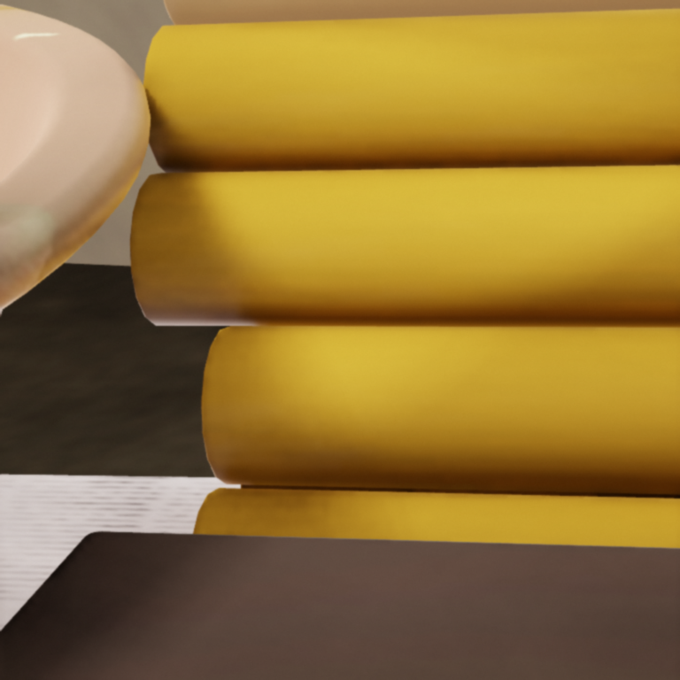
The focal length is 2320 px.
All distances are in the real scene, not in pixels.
point x=501, y=28 to point x=22, y=657 straight line ... 0.198 m
range to point x=326, y=348 ... 0.507 m
point x=446, y=19 vs point x=22, y=657 depth delta ... 0.134 m
foreground pick, point x=51, y=650 vs point x=501, y=28 ... point x=51, y=650
point x=341, y=459 z distance from camera ... 0.505 m
